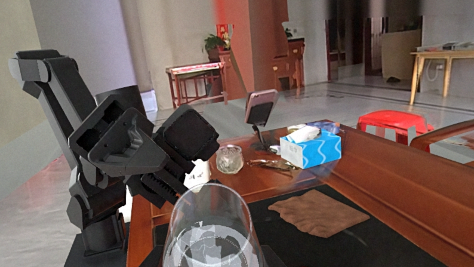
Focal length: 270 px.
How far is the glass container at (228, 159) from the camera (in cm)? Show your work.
Physical size ~ 7.4 cm
Opposite edges: (216, 160), (243, 158)
Size in the image = sqrt((243 - 216)**2 + (160 - 158)**2) = 27 px
Distance = focal length * physical size / size in the image = 270 * 7.4 / 27 = 74.0 cm
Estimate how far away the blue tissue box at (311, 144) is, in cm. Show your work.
Physical size ~ 16.8 cm
Opposite edges: (280, 154), (340, 136)
Size in the image = sqrt((340 - 280)**2 + (154 - 136)**2) = 63 px
Distance = focal length * physical size / size in the image = 270 * 16.8 / 63 = 72.0 cm
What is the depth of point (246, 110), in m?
0.82
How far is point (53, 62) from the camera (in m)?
0.42
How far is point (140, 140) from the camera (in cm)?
22.1
